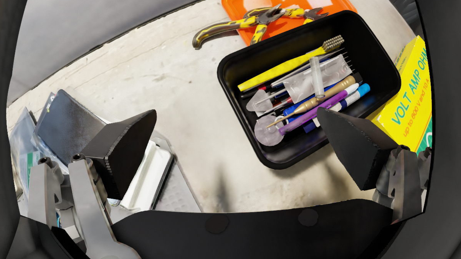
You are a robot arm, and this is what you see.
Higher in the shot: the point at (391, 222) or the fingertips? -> the fingertips
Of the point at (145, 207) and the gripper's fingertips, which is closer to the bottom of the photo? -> the point at (145, 207)
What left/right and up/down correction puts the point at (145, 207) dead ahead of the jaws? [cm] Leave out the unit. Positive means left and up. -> (+9.2, -13.0)
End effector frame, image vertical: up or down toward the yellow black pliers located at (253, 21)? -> up
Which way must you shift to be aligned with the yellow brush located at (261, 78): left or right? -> right
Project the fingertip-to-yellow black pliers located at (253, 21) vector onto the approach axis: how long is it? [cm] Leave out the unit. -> 15.2
